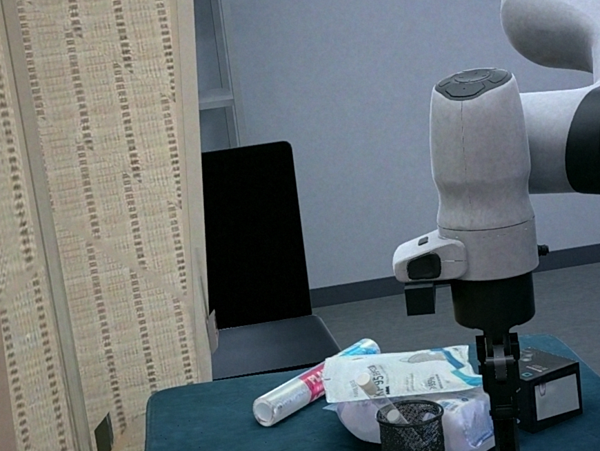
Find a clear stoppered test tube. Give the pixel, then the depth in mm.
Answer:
(377, 393), 1586 mm

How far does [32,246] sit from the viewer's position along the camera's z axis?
1.484 meters

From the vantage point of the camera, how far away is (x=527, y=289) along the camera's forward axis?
1140mm

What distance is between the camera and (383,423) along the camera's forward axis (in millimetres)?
1634

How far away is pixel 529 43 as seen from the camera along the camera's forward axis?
1344mm

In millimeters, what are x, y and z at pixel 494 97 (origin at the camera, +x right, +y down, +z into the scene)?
(168, -110, 1093)

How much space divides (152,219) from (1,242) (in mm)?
719

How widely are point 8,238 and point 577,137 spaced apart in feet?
2.182

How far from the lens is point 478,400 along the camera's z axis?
1.696 meters

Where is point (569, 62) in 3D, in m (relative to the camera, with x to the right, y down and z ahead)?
(0.281, -0.170, 1.325)

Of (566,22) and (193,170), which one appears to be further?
(193,170)

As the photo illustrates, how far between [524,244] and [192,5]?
116.2 cm

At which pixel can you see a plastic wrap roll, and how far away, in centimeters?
(263, 405), 192.9 centimeters

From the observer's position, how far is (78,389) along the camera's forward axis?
155.2 centimetres

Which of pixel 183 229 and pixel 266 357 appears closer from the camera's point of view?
pixel 183 229

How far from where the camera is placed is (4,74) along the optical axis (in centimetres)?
144.2

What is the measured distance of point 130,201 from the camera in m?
2.130

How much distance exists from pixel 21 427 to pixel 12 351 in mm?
89
